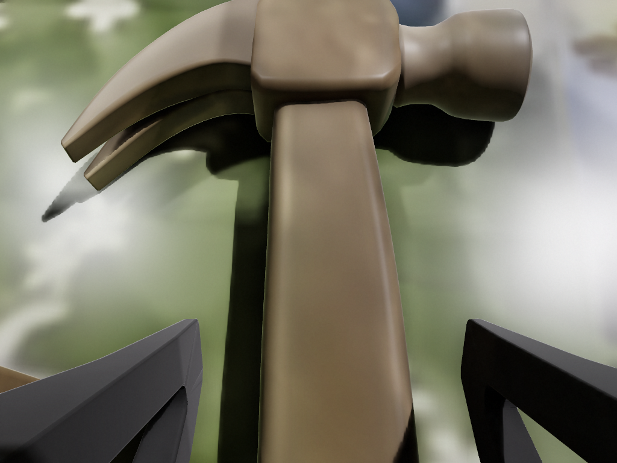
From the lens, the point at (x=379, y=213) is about 12.4cm away.
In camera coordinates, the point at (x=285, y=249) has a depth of 12.2cm.
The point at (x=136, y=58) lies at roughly 14.0cm from the camera.
